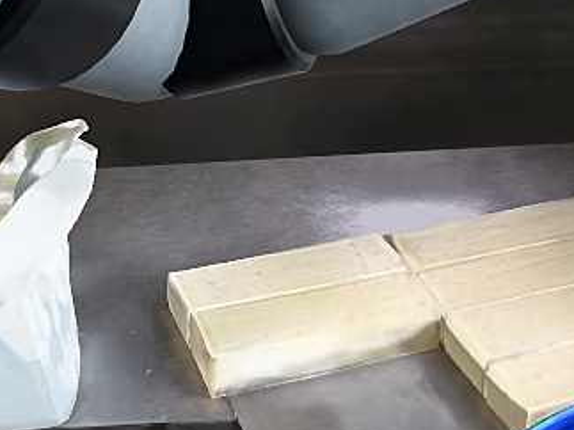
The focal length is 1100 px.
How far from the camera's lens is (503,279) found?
1.043m

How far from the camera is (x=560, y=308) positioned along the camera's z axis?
3.251ft

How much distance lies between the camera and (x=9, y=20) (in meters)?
0.322

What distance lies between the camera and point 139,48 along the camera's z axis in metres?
0.423

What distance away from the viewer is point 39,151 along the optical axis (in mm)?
957

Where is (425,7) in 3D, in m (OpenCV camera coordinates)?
(0.055, -0.082, 0.450)

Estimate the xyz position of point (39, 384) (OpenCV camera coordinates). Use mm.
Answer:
(-206, 141, 907)

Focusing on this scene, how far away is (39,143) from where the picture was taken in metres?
0.968

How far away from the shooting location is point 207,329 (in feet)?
3.211

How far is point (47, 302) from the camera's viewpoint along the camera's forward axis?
2.930ft
